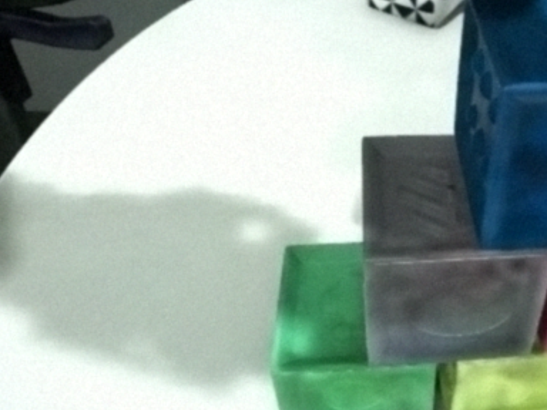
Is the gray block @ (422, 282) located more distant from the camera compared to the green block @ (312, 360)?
No.
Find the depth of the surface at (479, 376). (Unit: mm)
Roughly 205 millimeters.
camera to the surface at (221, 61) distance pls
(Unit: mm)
Roughly 448 millimeters.
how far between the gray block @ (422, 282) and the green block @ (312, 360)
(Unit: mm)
Roughly 53 millimeters.
